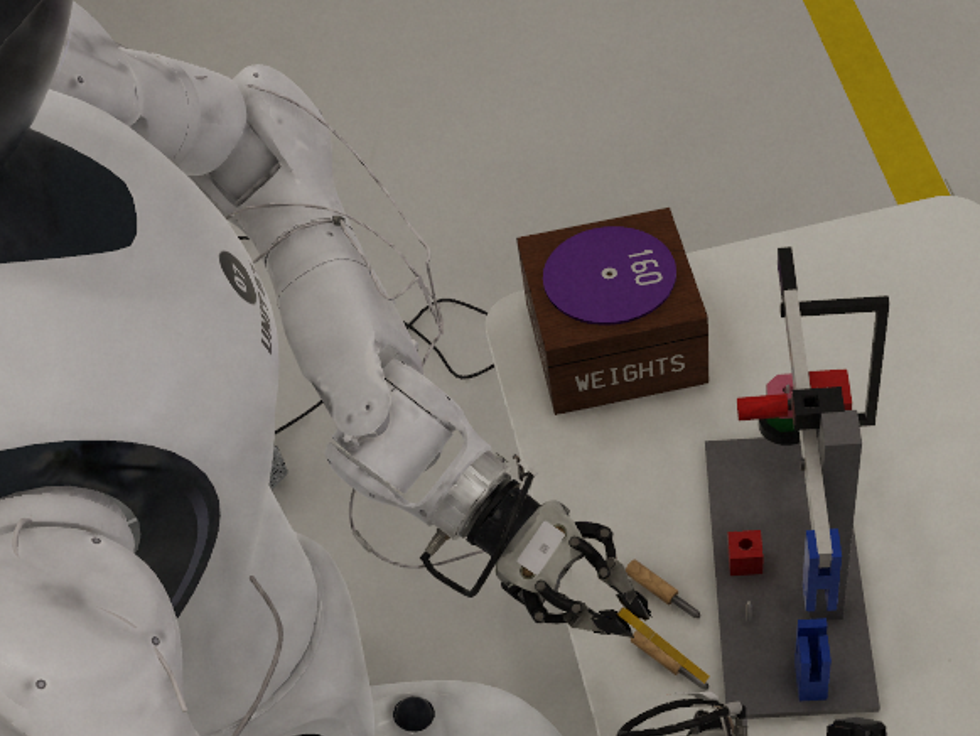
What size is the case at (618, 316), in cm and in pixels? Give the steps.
True size ≈ 19.7 cm
Edge pixels: (598, 221), (635, 398)
Size in the image = √((635 − 598)² + (398 − 221)²) = 181 px
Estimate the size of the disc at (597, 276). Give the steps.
True size ≈ 14.0 cm
Edge pixels: (543, 276), (676, 276)
Size in the image = 676 − 543 = 133 px
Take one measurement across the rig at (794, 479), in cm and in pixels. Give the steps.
True size ≈ 37.7 cm
Edge pixels: (789, 717), (798, 302)
Size in the image = √((798 − 789)² + (717 − 302)²) = 415 px
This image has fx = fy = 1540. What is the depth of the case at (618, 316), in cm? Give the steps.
Depth = focal length × true size / size in the image = 1540 × 19.7 / 181 = 167.6 cm
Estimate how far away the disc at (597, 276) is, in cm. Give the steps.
Depth = focal length × true size / size in the image = 1540 × 14.0 / 133 = 162.1 cm
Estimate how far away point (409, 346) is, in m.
1.28
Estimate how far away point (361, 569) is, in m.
2.41
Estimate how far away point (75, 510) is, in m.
0.83
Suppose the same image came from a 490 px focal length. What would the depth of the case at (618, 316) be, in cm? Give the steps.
Depth = focal length × true size / size in the image = 490 × 19.7 / 181 = 53.3 cm
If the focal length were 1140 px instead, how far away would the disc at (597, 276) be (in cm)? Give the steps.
Depth = focal length × true size / size in the image = 1140 × 14.0 / 133 = 120.0 cm
